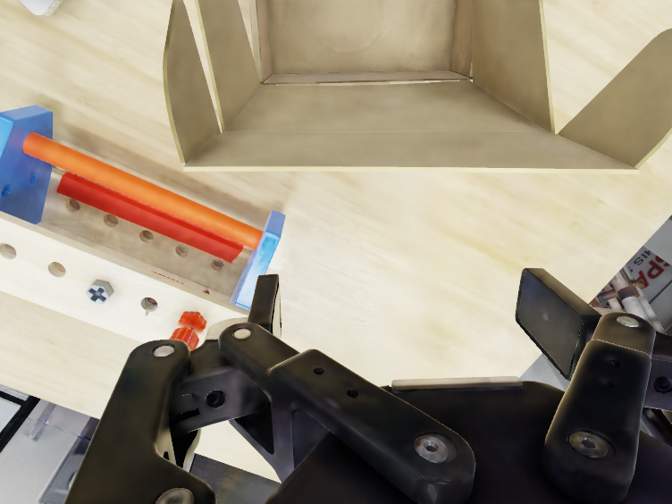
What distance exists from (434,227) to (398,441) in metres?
0.429

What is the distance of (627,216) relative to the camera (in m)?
0.486

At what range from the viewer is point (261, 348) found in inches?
4.13

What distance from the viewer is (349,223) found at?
482 mm

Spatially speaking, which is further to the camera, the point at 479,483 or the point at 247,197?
the point at 247,197

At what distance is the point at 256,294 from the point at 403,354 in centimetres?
45.2

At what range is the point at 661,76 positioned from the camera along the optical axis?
0.189m

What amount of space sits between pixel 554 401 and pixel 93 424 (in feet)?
2.744

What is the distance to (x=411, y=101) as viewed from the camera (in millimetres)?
298

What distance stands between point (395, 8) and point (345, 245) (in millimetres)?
233

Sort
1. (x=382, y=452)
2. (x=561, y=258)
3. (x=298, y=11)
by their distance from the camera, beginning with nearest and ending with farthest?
(x=382, y=452)
(x=298, y=11)
(x=561, y=258)

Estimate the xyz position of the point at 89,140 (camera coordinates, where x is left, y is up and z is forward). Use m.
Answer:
(0.247, 0.112, 0.436)

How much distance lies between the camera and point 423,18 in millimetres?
395

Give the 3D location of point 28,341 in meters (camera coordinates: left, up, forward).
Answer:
(0.386, -0.112, 0.542)

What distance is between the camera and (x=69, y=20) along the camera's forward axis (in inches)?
15.33

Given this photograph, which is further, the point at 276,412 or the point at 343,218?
the point at 343,218

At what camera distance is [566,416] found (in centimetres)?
7.9
